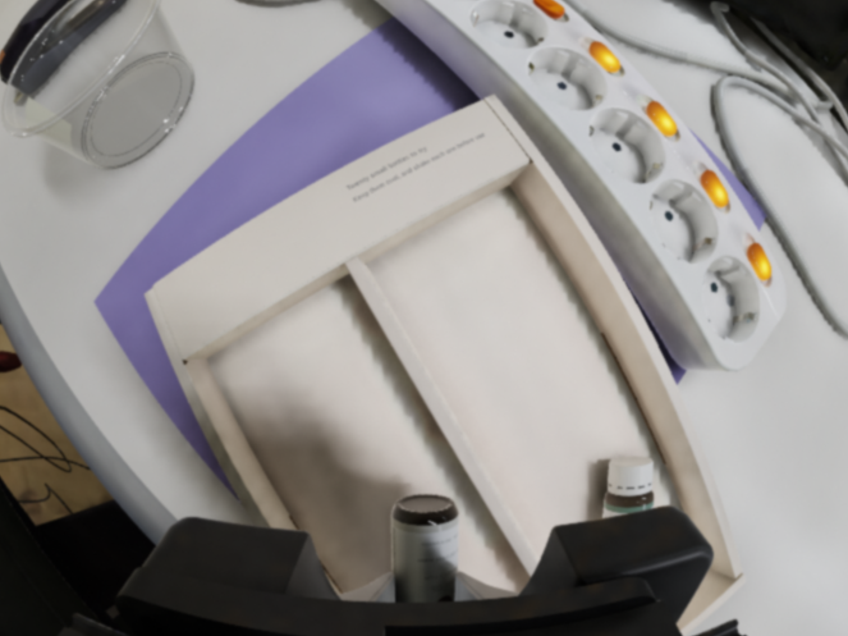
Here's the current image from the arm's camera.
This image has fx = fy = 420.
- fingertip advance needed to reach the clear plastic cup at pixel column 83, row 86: 117 mm
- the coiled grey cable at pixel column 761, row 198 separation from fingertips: 283 mm
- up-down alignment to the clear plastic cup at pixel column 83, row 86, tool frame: 233 mm up
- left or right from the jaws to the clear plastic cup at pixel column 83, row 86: Left
